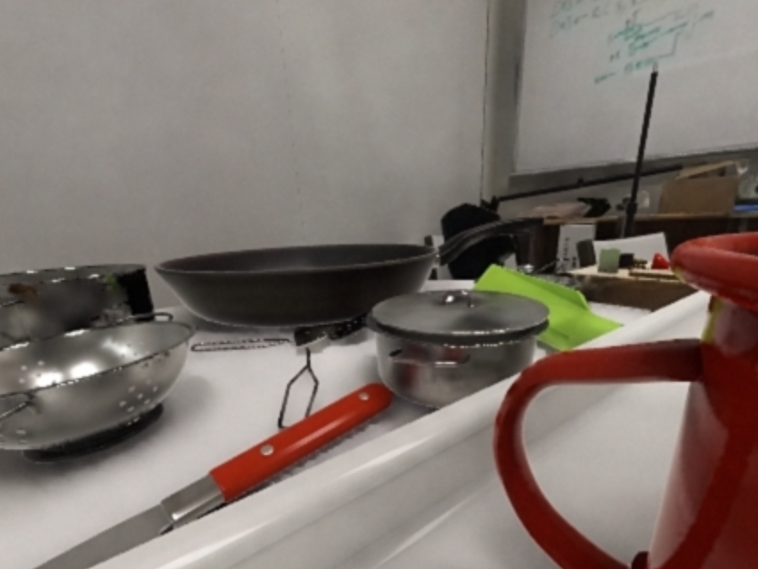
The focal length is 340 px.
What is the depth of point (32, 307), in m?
0.20
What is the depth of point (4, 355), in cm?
16.4
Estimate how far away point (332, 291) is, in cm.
28.6
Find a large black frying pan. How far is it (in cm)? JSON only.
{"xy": [277, 304], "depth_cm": 28.4}
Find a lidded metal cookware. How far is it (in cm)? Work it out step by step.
Position in the image: (512, 318)
Edge pixels: (373, 312), (548, 312)
Apparent size = 548 - 373 = 175 px
Real size ≈ 9.6 cm
Distance = focal length · real size / apparent size = 340 · 9.6 / 175 = 18.7 cm
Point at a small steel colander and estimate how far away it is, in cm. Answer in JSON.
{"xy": [84, 400], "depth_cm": 12.4}
